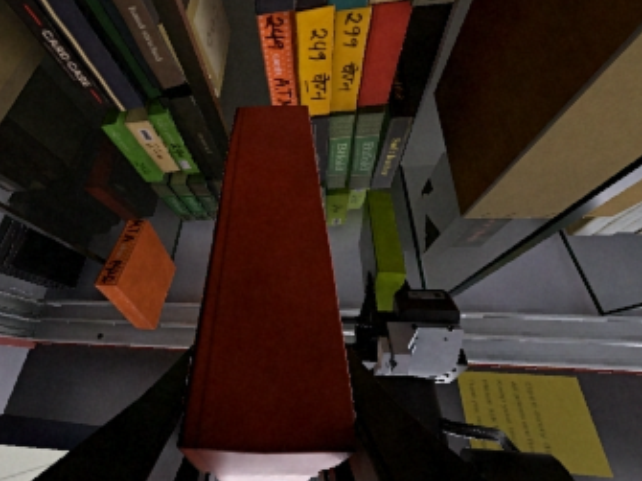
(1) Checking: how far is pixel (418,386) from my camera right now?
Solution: 289 mm
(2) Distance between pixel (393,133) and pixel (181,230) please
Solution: 407 mm
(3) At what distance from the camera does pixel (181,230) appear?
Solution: 556 mm
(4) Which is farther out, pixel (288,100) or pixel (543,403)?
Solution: Pixel (543,403)
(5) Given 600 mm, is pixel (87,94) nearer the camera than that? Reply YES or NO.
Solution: YES
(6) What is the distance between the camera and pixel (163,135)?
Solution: 348 mm
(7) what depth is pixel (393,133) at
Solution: 350 mm
